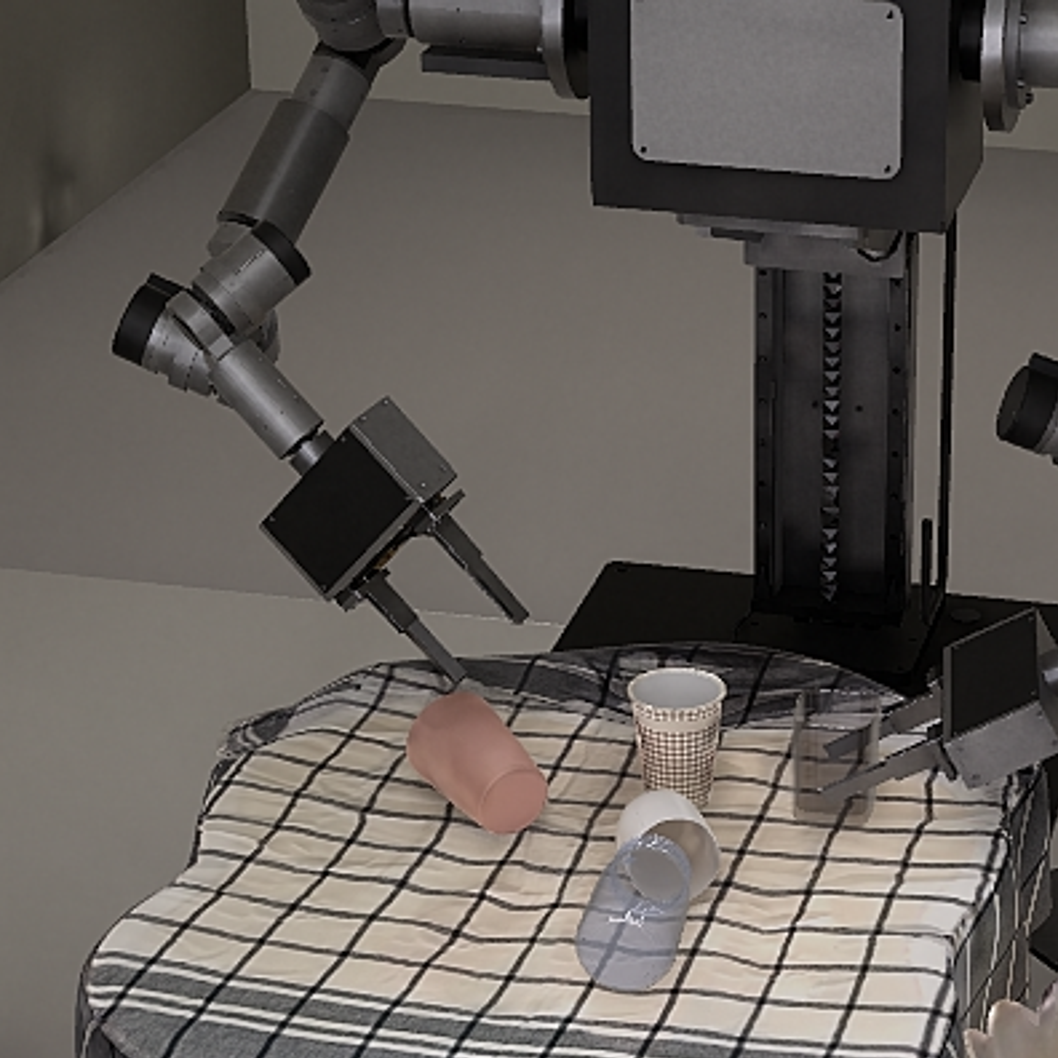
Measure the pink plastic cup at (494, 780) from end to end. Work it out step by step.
True span ≈ 11.9 cm
Opposite edges: (425, 711), (533, 819)
Span in pixels = √((533 - 425)² + (819 - 711)²) = 153 px
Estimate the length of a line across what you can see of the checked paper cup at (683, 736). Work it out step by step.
True span ≈ 6.2 cm
Opposite edges: (636, 730), (718, 741)
Span in pixels = √((718 - 636)² + (741 - 730)²) = 83 px
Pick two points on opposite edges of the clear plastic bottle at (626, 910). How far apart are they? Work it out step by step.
True span ≈ 6.7 cm
Opposite edges: (590, 900), (683, 926)
Span in pixels = √((683 - 590)² + (926 - 900)²) = 97 px
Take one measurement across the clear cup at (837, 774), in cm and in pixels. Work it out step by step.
True span ≈ 10.5 cm
Opposite edges: (837, 689), (837, 827)
Span in pixels = 827 - 689 = 138 px
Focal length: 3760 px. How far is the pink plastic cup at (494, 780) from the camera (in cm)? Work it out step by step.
Depth = focal length × true span / span in pixels = 3760 × 11.9 / 153 = 292.4 cm
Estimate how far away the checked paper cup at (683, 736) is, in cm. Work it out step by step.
Depth = focal length × true span / span in pixels = 3760 × 6.2 / 83 = 280.9 cm
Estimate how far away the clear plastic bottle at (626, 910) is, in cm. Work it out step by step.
Depth = focal length × true span / span in pixels = 3760 × 6.7 / 97 = 259.7 cm
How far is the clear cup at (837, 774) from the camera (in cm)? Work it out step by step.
Depth = focal length × true span / span in pixels = 3760 × 10.5 / 138 = 286.1 cm
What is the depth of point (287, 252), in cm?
272.4
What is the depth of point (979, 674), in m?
2.773
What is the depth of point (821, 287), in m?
3.305
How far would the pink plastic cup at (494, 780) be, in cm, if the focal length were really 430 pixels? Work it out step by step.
Depth = focal length × true span / span in pixels = 430 × 11.9 / 153 = 33.4 cm
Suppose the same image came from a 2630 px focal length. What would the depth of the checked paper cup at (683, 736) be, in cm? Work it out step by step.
Depth = focal length × true span / span in pixels = 2630 × 6.2 / 83 = 196.5 cm
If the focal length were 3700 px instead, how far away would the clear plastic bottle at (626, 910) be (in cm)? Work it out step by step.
Depth = focal length × true span / span in pixels = 3700 × 6.7 / 97 = 255.6 cm
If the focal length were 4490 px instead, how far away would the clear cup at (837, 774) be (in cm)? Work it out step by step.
Depth = focal length × true span / span in pixels = 4490 × 10.5 / 138 = 341.6 cm
